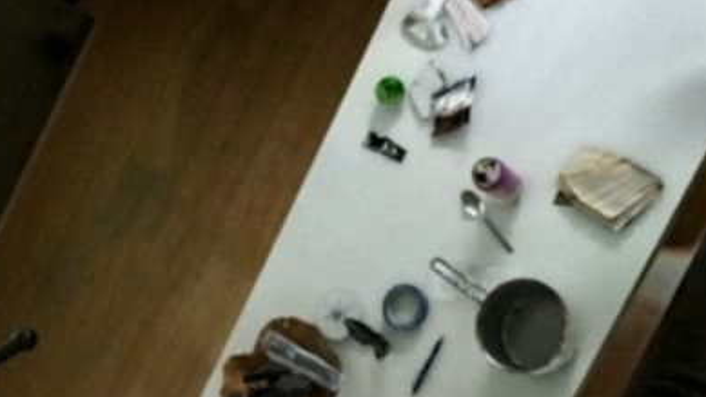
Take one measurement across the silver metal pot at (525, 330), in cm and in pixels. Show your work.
Actual size ≈ 15.2 cm
Edges: (490, 362), (508, 280)
Size in the image = √((508 - 490)² + (362 - 280)²) = 84 px
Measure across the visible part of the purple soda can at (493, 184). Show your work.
Actual size ≈ 6.5 cm
Edges: (486, 194), (508, 166)
Size in the image = √((508 - 486)² + (194 - 166)²) = 36 px
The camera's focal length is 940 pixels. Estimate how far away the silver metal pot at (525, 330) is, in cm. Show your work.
Depth = focal length · actual size / size in the image = 940 · 15.2 / 84 = 170.1 cm
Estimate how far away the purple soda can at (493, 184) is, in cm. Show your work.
Depth = focal length · actual size / size in the image = 940 · 6.5 / 36 = 169.7 cm
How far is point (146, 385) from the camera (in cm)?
322.9
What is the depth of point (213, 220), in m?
3.179
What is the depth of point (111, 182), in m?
3.461
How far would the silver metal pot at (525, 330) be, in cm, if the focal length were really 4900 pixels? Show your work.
Depth = focal length · actual size / size in the image = 4900 · 15.2 / 84 = 886.7 cm
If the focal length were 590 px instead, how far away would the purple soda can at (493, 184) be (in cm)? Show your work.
Depth = focal length · actual size / size in the image = 590 · 6.5 / 36 = 106.5 cm
